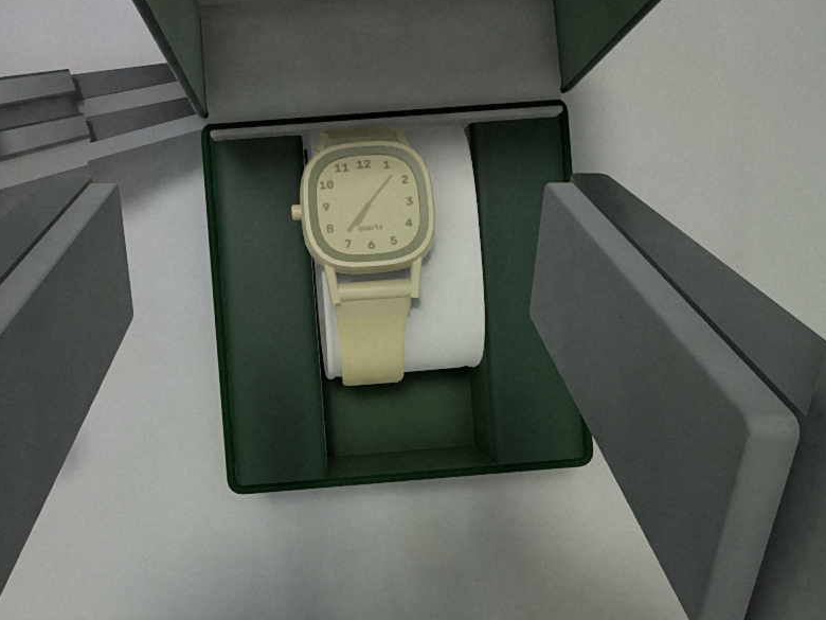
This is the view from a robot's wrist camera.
The left/right gap between the gripper fingers and the cream watch near column 367, row 180 measures 0.010 meters to the right.
Measured along the approach axis, the fingertips are short of the cream watch near column 367, row 180 by 0.105 meters.
To grasp pixel column 577, row 455, the jaws have to slide right.
In end-effector coordinates, the vertical delta from the gripper's pointing axis to pixel column 577, row 455 is 0.100 meters down.
